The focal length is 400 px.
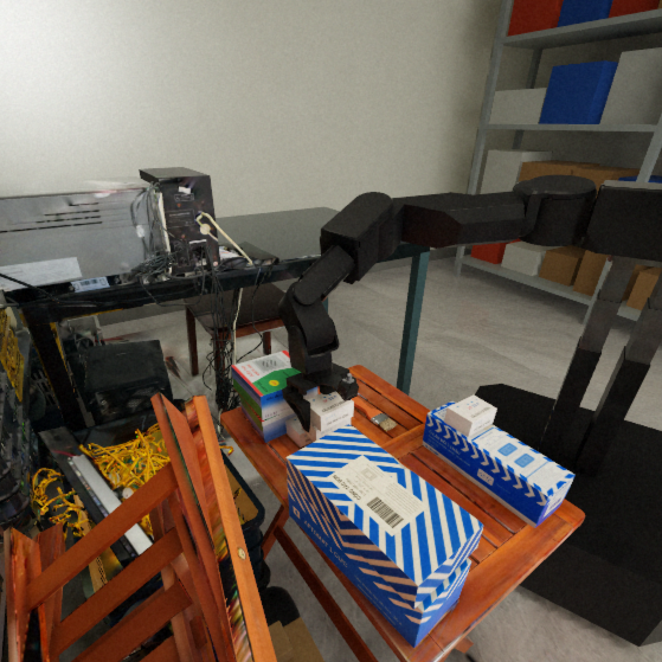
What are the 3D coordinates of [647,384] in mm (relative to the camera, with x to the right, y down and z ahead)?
(1494, 266, 1955)

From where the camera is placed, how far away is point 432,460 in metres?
0.77

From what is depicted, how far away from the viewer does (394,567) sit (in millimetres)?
435

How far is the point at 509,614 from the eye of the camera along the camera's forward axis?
97.1 cm

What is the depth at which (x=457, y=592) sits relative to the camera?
1.659 feet

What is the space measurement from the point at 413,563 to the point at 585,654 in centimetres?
84.1

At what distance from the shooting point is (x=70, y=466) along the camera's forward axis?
2.668 ft

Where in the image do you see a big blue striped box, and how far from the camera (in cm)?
(432, 528), 47.4 cm

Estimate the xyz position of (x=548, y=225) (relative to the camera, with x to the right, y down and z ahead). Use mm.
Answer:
(419, -198, 820)

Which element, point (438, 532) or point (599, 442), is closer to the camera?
point (438, 532)

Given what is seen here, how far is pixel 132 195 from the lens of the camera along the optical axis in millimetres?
884

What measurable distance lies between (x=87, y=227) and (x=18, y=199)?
120 mm

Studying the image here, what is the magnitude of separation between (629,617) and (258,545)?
0.84 m

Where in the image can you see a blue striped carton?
(351, 559)

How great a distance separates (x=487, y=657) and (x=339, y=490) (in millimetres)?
739

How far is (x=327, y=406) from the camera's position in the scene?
0.71 m

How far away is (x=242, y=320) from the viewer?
1515 millimetres

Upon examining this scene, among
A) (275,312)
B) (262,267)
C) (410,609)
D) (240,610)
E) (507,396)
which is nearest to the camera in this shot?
(240,610)
